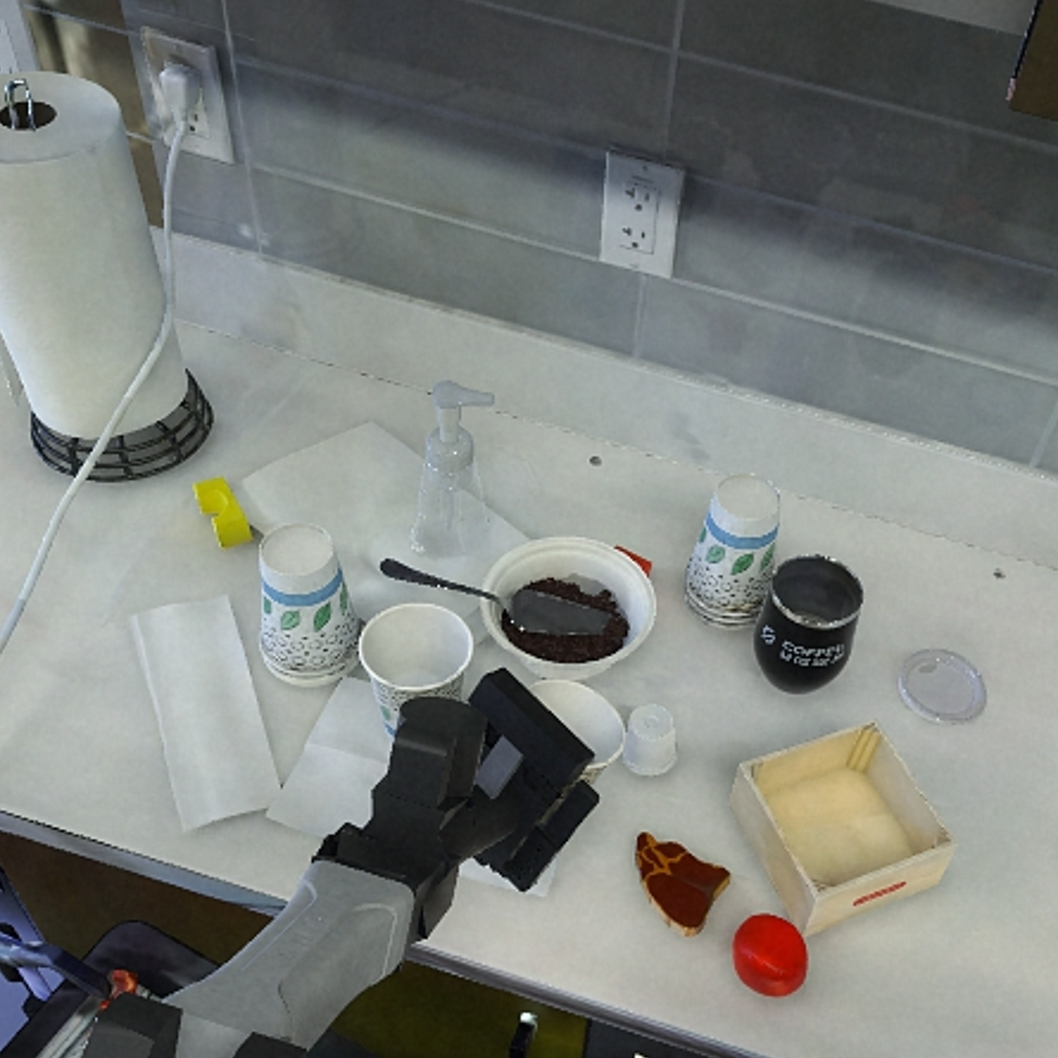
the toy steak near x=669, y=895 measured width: 67 mm
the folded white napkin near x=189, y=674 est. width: 80 mm
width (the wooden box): 146 mm
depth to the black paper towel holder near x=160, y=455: 1249 mm
